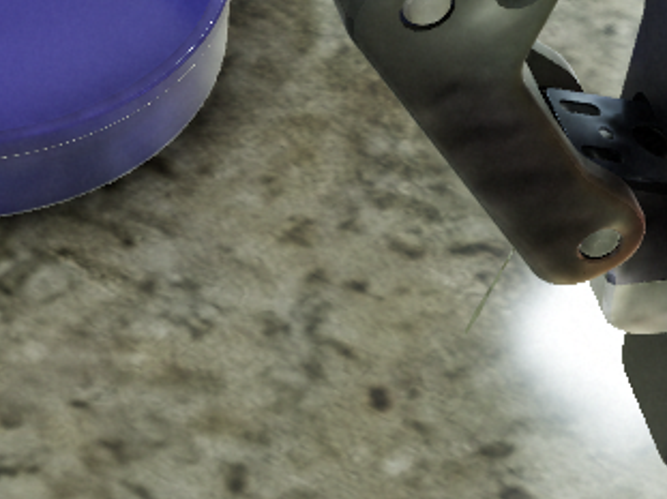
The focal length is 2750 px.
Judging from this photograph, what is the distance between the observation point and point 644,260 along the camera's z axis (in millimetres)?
328

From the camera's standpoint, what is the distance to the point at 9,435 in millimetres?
489

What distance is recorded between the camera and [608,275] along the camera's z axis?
0.329 meters

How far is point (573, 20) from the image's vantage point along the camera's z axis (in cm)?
57.7

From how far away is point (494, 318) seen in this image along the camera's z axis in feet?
1.694

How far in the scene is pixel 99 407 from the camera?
0.495 m

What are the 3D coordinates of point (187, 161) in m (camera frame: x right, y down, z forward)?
(-0.029, -0.017, 0.540)

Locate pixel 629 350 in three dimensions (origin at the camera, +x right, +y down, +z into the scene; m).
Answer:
(0.039, 0.013, 0.365)

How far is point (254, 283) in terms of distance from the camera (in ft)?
1.702

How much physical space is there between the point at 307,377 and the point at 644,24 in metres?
0.189

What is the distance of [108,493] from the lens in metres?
0.481

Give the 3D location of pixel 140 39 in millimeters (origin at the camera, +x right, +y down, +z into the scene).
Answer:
(-39, -43, 561)

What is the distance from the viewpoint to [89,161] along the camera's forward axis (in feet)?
1.717
